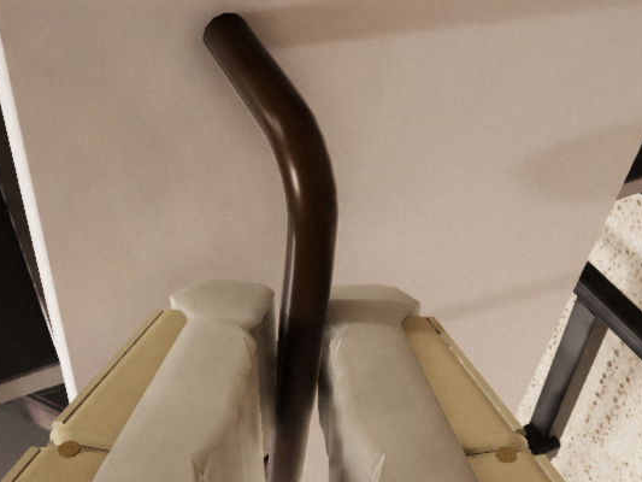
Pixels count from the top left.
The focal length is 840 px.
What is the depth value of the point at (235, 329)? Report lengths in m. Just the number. 0.118
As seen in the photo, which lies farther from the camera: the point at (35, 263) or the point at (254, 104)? point at (35, 263)
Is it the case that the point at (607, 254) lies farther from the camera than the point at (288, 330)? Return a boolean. True
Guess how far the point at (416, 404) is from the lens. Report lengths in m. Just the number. 0.104
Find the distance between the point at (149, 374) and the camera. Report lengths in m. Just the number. 0.111
